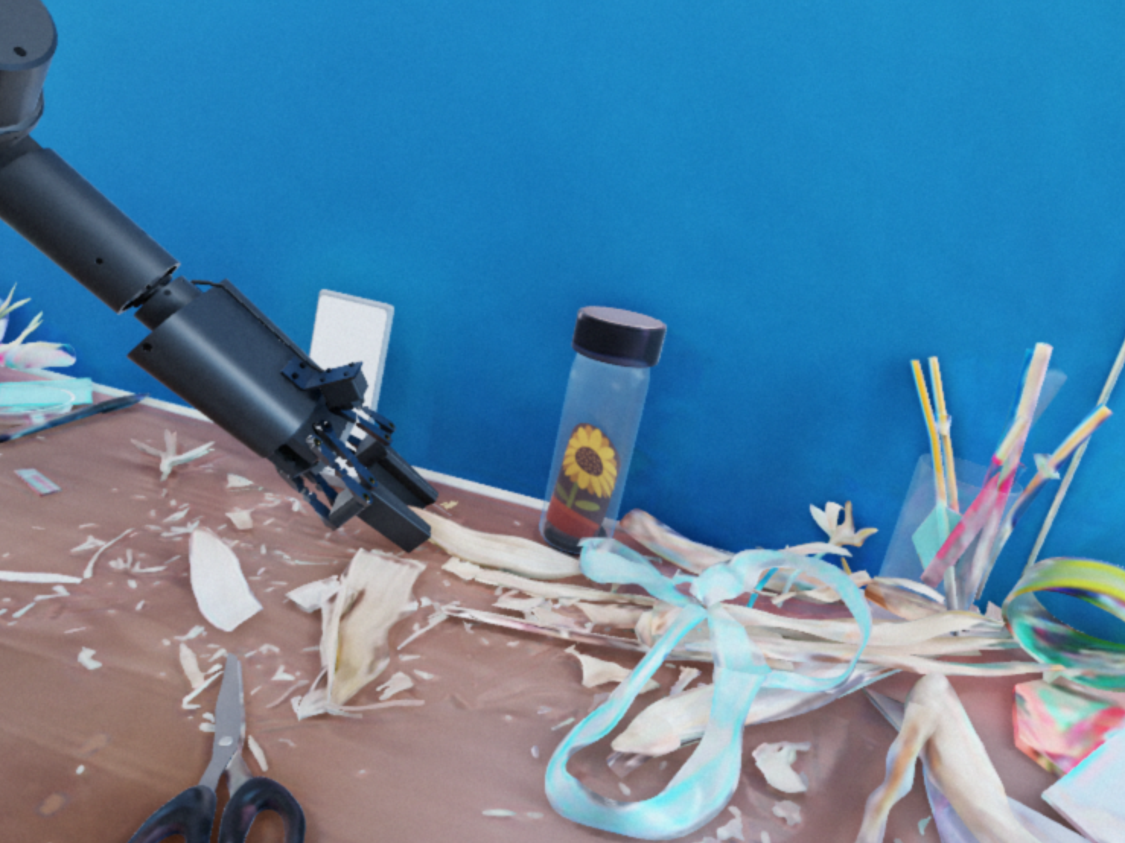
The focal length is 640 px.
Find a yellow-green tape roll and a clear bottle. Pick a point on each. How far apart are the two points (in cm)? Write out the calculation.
Yellow-green tape roll: pixel (1118, 586), depth ≈ 45.8 cm
Clear bottle: pixel (615, 400), depth ≈ 46.6 cm
Gap in the image plane ≈ 38.2 cm
Depth gap = 46.6 - 45.8 = 0.8 cm
Total distance = sqrt(gap in the image plane^2 + depth gap^2) = sqrt(38.2^2 + 0.8^2) = 38.2 cm
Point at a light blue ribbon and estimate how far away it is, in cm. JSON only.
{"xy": [719, 775], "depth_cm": 32.1}
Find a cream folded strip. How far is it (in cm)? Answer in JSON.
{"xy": [959, 761], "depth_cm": 33.5}
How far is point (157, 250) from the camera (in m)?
0.380
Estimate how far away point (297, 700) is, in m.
0.325
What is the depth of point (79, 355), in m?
0.651
